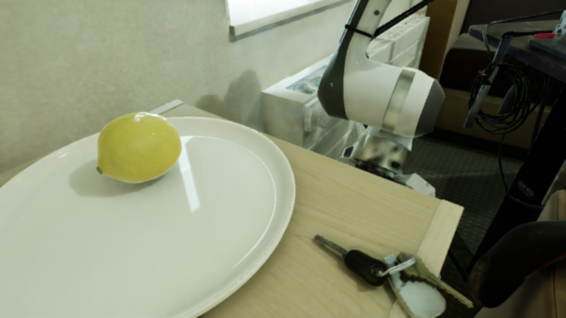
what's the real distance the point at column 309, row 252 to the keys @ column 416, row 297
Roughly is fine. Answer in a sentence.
It's about 0.08 metres.
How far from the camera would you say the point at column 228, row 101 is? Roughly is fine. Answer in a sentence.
I'd say 0.71 metres.
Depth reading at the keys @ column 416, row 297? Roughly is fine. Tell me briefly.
Roughly 0.20 metres.
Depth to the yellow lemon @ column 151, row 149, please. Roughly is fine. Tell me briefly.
Roughly 0.27 metres.
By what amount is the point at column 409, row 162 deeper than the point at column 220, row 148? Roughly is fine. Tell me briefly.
1.19 metres, approximately.
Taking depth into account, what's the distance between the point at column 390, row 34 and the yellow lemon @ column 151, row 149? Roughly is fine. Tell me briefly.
Just about 1.15 metres.
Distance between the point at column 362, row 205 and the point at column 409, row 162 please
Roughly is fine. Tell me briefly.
Roughly 1.37 metres in a straight line.
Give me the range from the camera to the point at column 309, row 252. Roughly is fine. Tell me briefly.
Approximately 0.24 metres.
